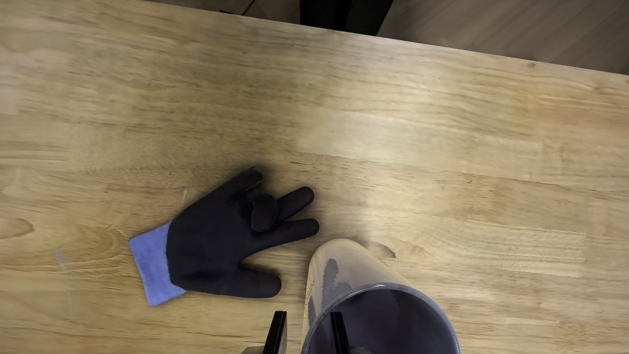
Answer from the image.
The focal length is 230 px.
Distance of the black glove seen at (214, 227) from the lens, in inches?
8.8 inches

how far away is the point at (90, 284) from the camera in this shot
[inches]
9.0 inches

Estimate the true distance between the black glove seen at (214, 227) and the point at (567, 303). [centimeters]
39.6 centimeters

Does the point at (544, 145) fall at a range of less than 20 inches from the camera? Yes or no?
yes

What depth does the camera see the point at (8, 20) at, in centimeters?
23.0 centimeters

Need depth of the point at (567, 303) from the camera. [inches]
10.0 inches

